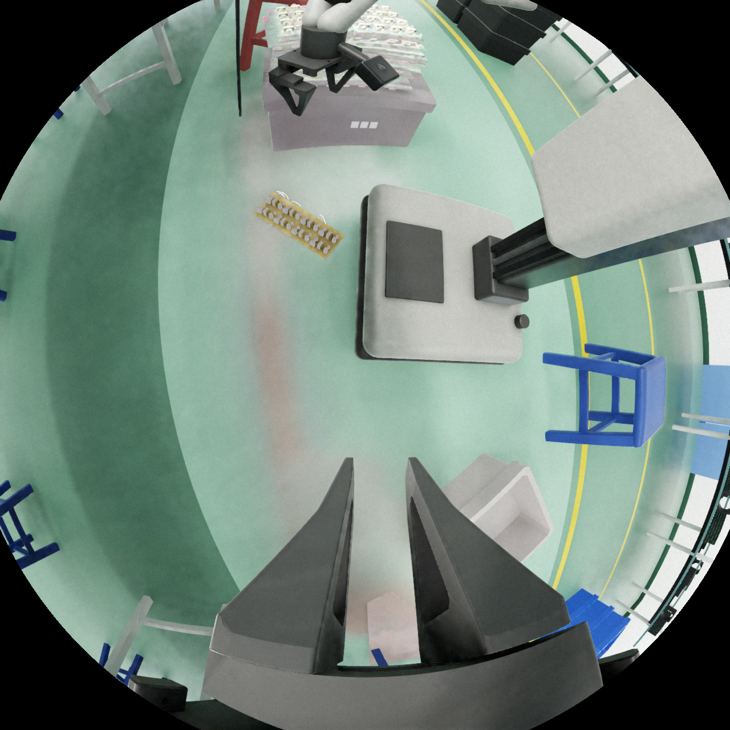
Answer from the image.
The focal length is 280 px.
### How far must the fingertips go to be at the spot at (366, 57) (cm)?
41.0

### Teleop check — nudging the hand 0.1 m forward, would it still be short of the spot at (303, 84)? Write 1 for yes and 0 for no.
1

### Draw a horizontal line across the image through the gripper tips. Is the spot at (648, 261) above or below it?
above

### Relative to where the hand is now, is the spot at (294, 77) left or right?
left

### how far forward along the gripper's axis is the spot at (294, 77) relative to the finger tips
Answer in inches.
11.0

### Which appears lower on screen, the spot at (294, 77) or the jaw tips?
the jaw tips

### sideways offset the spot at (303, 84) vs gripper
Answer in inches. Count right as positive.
-3.2

